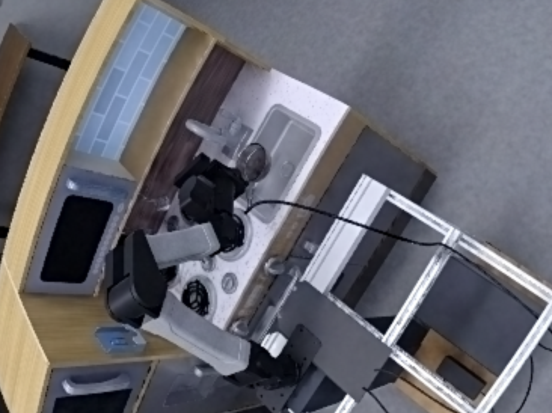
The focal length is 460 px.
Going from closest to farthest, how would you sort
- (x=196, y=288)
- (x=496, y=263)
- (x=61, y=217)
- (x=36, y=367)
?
1. (x=496, y=263)
2. (x=36, y=367)
3. (x=61, y=217)
4. (x=196, y=288)

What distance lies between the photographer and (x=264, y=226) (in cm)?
109.0

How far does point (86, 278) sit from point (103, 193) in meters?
0.239

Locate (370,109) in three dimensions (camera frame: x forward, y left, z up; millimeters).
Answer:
(1687, -344, 369)

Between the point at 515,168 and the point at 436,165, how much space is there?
26.9 cm

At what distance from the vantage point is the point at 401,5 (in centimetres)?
168.6

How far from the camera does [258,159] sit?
1121 mm

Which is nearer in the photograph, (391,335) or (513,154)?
(391,335)

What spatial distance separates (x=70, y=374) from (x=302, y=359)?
484 millimetres

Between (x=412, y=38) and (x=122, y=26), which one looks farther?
(x=412, y=38)

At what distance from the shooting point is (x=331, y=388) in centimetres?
91.1

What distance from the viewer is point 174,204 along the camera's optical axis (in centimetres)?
131.8

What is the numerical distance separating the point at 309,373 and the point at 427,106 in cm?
106.7

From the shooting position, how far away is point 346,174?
113.7 centimetres

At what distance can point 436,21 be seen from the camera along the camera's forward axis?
1.579 m

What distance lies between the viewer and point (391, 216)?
4.614 feet

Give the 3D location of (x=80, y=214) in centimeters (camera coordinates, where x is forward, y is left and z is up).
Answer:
(97.2, 43.5, -0.8)

